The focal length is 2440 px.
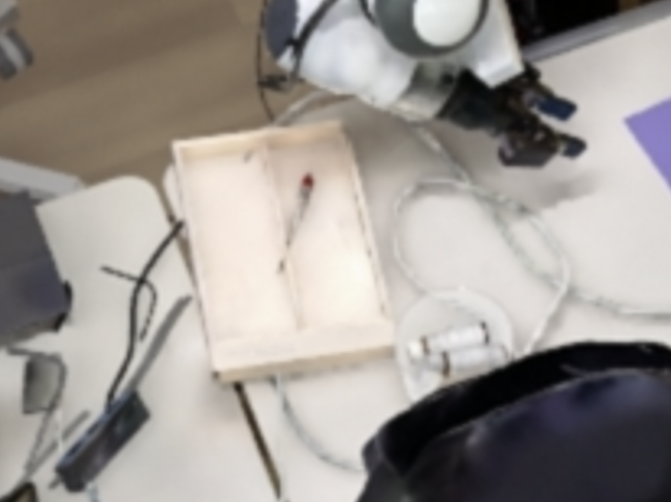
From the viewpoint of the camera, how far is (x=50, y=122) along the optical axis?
350.4 centimetres

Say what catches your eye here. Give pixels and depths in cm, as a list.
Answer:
- wooden tray (346, 281): 244.9 cm

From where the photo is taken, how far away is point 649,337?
7.835 ft

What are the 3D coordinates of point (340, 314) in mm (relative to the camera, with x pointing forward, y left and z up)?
(2426, -5, -63)

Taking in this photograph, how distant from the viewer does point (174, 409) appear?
239.3 centimetres

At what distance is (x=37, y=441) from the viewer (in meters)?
2.372

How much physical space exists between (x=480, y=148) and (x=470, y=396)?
67.5 cm

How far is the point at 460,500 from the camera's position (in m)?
1.804

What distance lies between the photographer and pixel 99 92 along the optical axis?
11.565 ft

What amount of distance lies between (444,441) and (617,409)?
0.446 ft

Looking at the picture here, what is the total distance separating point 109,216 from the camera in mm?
2524

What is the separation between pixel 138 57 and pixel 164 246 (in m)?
1.104

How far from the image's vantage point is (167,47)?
356.0 centimetres

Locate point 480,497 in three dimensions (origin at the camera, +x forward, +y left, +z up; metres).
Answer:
(1.800, -0.107, -0.181)
